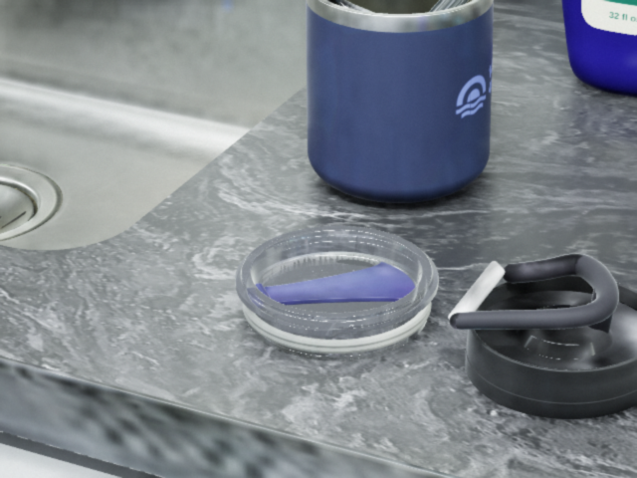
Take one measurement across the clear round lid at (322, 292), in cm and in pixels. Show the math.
Real size ≈ 8.5 cm
Opposite edges: (236, 292), (435, 292)
Size in the image = 435 - 236 = 199 px
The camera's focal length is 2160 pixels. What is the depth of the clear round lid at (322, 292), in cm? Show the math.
Depth = focal length × real size / size in the image = 2160 × 8.5 / 199 = 92.3 cm
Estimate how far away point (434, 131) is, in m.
1.013
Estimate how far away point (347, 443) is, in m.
0.856
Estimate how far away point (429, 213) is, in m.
1.032
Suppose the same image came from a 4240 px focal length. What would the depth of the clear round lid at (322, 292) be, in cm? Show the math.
Depth = focal length × real size / size in the image = 4240 × 8.5 / 199 = 181.1 cm
